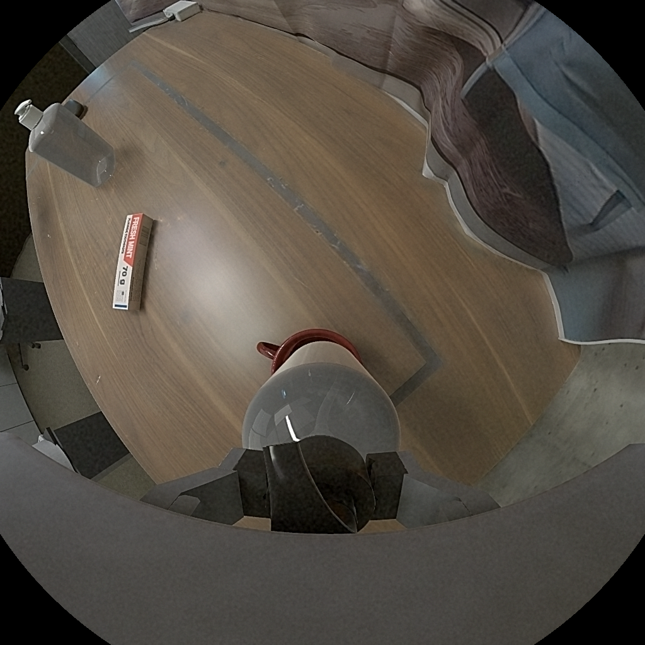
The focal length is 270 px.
Question: Of the toothpaste box at pixel (132,231) and pixel (382,458), which lies nearer to the camera?
Answer: pixel (382,458)

Question: How far off is pixel (608,227) from whoever took this picture? A rough figure will do. Don't use digits.
Answer: fourteen centimetres

Question: Compute the depth of the dispenser bottle at pixel (98,155) in camera coordinates. A rough figure will do. Don't use digits.
Answer: twenty-seven centimetres

Question: Between the dispenser bottle at pixel (98,155) and pixel (382,458), what's the distance? A rough figure will do. Don't use digits.
Answer: fifty-six centimetres

Question: From where this photo was taken, how far away is pixel (362,122)? A rough figure will do. Don't use digits.
Answer: thirty-three centimetres

Question: Depth to pixel (126,361), please. A rough figure will do. Don't use digits.
Answer: thirty-four centimetres

Question: Say whether pixel (284,77) sits closer to the lens than pixel (594,295) does. Write 1 for yes and 0 for no.
Answer: 0

